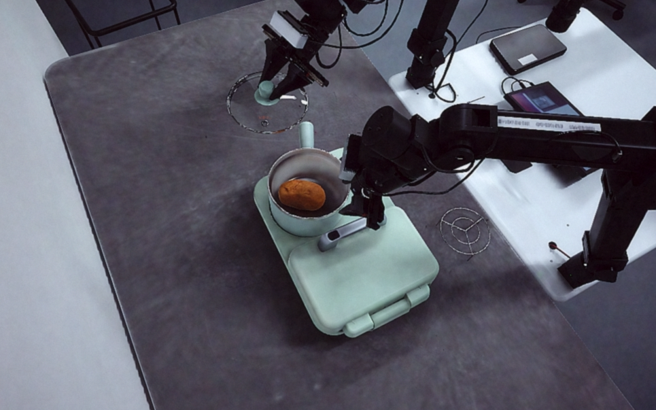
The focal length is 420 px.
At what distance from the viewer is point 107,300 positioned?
30.21 inches

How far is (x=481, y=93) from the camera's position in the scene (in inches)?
43.87

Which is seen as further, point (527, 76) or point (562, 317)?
point (527, 76)

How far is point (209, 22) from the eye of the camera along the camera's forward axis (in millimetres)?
1175

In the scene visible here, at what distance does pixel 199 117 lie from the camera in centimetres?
101.8

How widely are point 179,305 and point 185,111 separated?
478mm

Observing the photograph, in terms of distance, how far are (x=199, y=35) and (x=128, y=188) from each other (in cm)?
49.6

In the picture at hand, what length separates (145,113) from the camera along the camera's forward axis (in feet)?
3.31

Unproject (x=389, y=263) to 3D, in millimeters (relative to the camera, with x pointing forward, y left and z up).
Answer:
(781, -114, -109)

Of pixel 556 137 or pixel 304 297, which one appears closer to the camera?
pixel 556 137

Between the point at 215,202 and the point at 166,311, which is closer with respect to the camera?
the point at 166,311

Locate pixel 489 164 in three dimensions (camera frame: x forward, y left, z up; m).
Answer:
(1.013, -0.393, 0.099)

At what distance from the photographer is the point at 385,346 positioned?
0.80 m

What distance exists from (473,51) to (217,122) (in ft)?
2.43

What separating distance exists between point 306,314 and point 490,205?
490 mm

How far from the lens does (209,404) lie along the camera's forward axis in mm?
730

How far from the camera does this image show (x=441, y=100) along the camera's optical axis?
1.10 metres
